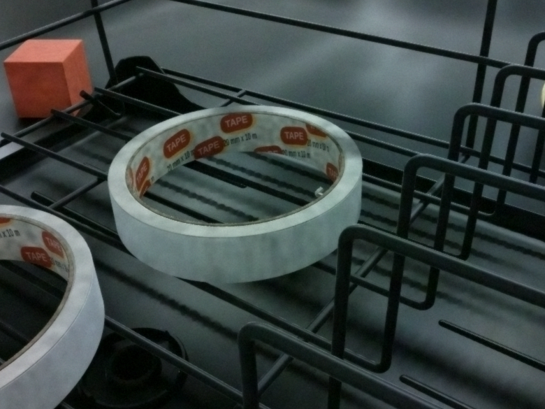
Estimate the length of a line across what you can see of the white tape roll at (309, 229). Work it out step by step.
True size ≈ 8.5 cm
Edges: (109, 194), (361, 194)
Apparent size = 361 - 109 = 252 px
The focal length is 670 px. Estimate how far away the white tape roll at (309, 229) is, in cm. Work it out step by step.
Depth = focal length · true size / apparent size = 670 · 8.5 / 252 = 22.6 cm
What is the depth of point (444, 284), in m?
0.251
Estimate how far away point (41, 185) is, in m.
0.317
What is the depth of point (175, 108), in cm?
37.4
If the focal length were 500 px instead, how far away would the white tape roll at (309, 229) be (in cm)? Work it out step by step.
Depth = focal length · true size / apparent size = 500 · 8.5 / 252 = 16.9 cm
